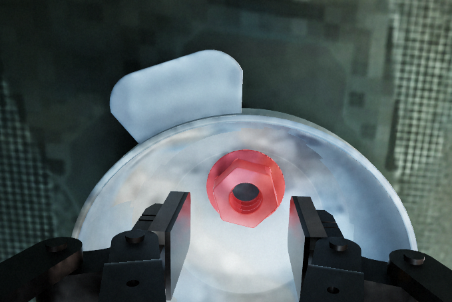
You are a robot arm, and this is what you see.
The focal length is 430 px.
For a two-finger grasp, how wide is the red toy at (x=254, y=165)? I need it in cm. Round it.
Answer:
3 cm
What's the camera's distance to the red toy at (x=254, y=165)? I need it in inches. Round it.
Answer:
7 in
